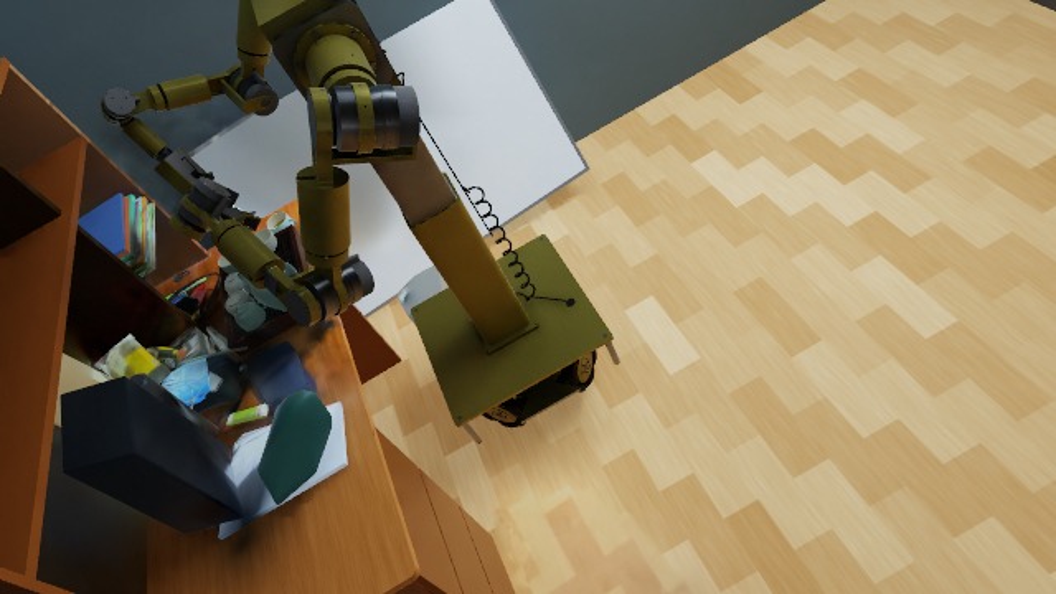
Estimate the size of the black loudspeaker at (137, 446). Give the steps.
True size ≈ 36.1 cm
Endpoints: (61, 407), (240, 499)
Size in pixels = √((240 - 61)² + (499 - 407)²) = 201 px
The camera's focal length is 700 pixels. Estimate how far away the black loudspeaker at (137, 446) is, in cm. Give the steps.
Depth = focal length × true size / size in pixels = 700 × 36.1 / 201 = 125.7 cm
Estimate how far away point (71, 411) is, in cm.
127.4
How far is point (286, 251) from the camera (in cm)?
179.0
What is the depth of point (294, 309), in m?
1.23
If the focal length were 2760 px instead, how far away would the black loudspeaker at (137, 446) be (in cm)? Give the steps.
Depth = focal length × true size / size in pixels = 2760 × 36.1 / 201 = 495.7 cm
